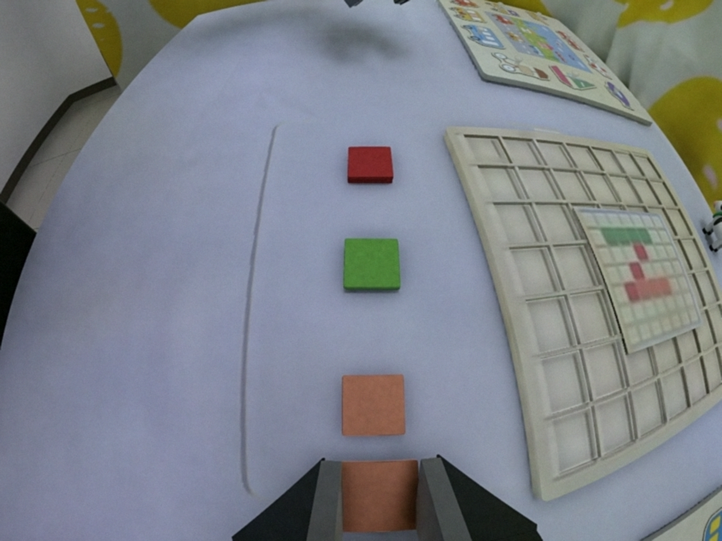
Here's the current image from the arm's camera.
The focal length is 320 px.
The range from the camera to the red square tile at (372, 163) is 0.18m.
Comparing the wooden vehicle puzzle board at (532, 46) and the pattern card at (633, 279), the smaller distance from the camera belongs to the pattern card.
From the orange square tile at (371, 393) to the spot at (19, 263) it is 0.37m.
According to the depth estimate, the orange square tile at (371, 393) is 0.12m from the camera.
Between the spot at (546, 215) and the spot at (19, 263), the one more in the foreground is the spot at (546, 215).
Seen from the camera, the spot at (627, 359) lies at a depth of 0.12m.
